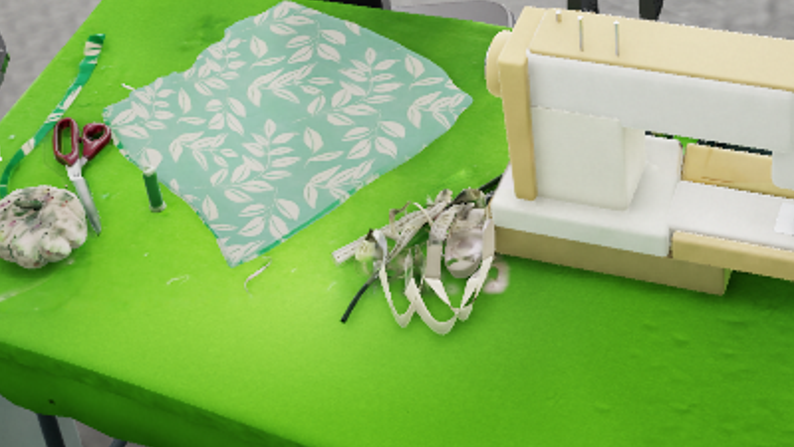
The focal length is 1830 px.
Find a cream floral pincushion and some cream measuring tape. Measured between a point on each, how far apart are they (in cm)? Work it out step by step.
Cream floral pincushion: at (26, 229), depth ~ 226.0 cm
Cream measuring tape: at (467, 257), depth ~ 216.0 cm
Gap in the image plane ~ 53.5 cm
Depth gap = 226.0 - 216.0 = 10.0 cm
Straight-line distance = sqrt(gap in the image plane**2 + depth gap**2) = sqrt(53.5**2 + 10.0**2) = 54.4 cm
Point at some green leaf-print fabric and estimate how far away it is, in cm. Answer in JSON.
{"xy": [264, 104], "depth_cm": 247.8}
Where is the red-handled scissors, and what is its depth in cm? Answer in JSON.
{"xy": [94, 146], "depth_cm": 244.3}
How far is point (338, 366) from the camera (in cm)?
208.0
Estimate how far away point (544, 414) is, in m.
1.98
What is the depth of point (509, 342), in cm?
207.5
